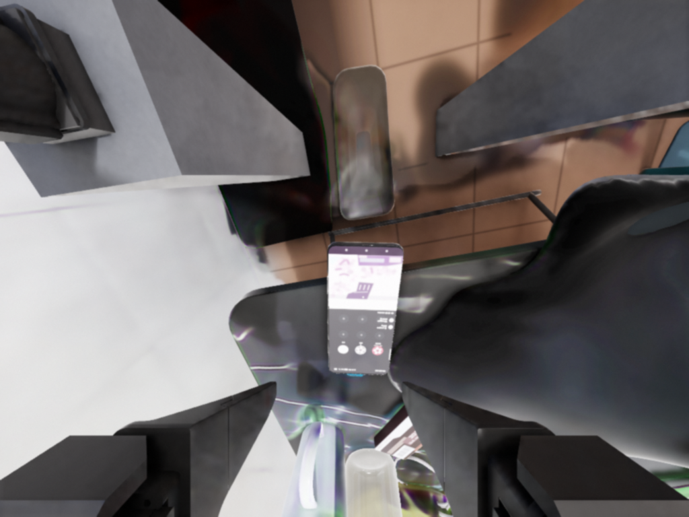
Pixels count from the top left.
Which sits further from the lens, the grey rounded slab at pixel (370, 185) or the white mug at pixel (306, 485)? the grey rounded slab
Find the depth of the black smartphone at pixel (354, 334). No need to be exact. approximately 23 centimetres
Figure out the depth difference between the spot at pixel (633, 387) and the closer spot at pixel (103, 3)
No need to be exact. approximately 6 centimetres
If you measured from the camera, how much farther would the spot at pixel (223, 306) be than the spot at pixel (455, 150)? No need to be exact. approximately 10 centimetres
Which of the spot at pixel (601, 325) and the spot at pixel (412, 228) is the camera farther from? the spot at pixel (412, 228)
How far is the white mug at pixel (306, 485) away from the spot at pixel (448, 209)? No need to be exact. approximately 85 centimetres
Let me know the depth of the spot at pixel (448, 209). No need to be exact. approximately 79 centimetres
